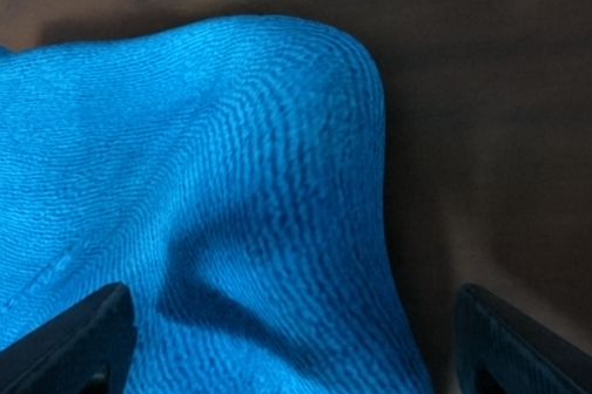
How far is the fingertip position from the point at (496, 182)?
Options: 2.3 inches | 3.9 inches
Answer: 2.3 inches
